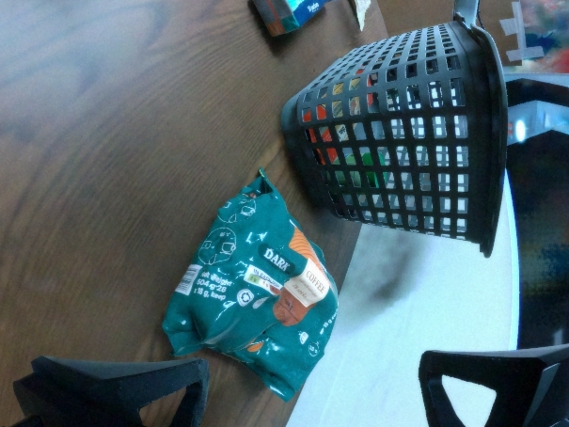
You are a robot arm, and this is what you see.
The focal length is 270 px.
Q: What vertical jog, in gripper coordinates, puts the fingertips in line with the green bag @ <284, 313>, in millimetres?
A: 28 millimetres down
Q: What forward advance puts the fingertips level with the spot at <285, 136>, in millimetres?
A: 252 millimetres
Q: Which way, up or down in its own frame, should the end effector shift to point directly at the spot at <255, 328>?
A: down
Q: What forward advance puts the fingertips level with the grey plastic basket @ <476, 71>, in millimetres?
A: 74 millimetres
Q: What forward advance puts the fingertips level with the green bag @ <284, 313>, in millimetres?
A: 168 millimetres
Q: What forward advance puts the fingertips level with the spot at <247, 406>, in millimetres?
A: 218 millimetres
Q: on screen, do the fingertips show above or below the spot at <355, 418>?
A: above
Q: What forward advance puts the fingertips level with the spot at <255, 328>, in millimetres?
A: 134 millimetres
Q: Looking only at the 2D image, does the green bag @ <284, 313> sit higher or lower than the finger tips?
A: higher
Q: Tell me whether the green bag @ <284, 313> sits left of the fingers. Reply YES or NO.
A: YES
